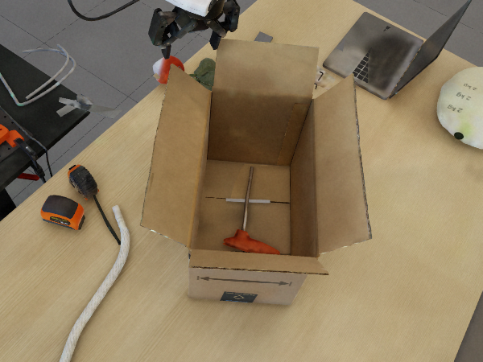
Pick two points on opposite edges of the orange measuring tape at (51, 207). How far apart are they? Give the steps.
Actual span ≈ 9.5 cm
Opposite edges: (42, 205), (85, 217)
Span in the image = √((85 - 42)² + (217 - 205)²) = 45 px
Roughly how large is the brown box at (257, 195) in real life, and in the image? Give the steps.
Actual span ≈ 50.4 cm
Opposite edges: (249, 302), (270, 42)
Span in the image = √((270 - 249)² + (302 - 42)²) = 261 px
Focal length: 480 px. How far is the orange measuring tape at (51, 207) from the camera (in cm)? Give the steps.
Depth = focal length × actual span / span in the image = 480 × 9.5 / 45 = 101.3 cm
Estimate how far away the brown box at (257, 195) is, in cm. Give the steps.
Depth = focal length × actual span / span in the image = 480 × 50.4 / 261 = 92.7 cm
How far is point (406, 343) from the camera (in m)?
0.97
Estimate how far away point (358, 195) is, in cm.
75.3
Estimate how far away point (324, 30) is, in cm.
146.9
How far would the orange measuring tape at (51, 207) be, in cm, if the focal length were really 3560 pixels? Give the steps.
Depth = focal length × actual span / span in the image = 3560 × 9.5 / 45 = 751.6 cm
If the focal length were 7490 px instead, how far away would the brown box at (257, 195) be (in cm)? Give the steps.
Depth = focal length × actual span / span in the image = 7490 × 50.4 / 261 = 1446.3 cm
